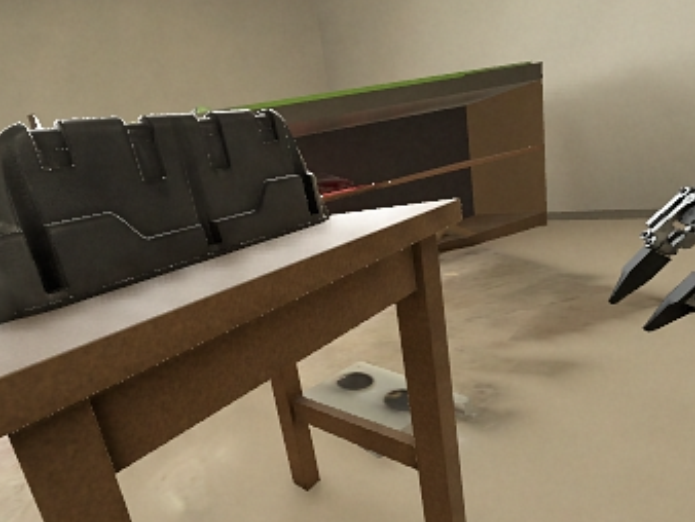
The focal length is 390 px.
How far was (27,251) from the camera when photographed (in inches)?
8.49

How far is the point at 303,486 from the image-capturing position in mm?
648

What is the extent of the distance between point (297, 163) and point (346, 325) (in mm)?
208

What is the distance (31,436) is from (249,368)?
13.3 centimetres

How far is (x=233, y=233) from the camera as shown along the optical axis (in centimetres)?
35.3

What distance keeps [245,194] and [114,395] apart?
0.248m

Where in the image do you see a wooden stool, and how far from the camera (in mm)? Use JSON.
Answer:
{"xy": [81, 416], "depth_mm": 153}

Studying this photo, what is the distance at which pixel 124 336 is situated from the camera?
15.7 cm

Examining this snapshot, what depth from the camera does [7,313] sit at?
209 millimetres

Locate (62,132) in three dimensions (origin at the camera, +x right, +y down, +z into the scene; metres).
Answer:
(-0.211, -0.097, 0.250)

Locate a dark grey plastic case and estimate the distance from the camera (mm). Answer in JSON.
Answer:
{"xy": [83, 222], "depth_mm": 246}

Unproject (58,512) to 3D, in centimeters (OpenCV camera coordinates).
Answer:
(-13.4, 11.7, 14.3)

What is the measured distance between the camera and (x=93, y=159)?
262 millimetres

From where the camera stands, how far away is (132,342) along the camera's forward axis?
0.160 meters

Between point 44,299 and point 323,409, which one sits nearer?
point 44,299

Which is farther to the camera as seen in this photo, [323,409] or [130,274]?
[323,409]

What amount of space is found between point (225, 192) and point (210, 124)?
0.065m

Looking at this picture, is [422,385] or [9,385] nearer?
[9,385]

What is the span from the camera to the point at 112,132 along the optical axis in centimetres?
27.6
